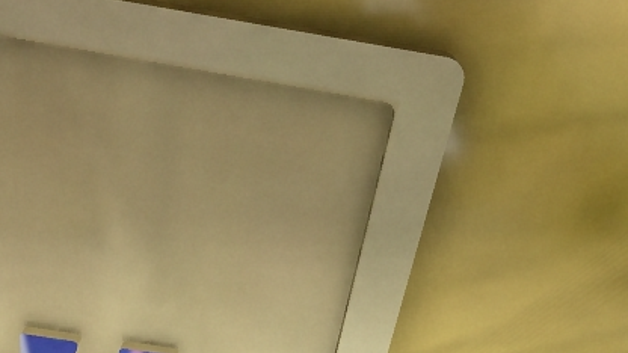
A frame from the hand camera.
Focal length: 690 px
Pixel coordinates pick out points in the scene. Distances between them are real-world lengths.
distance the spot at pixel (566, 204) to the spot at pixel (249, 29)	61 millimetres.
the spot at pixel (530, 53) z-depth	107 millimetres.
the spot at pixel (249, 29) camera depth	102 millimetres.
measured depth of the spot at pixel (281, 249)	121 millimetres.
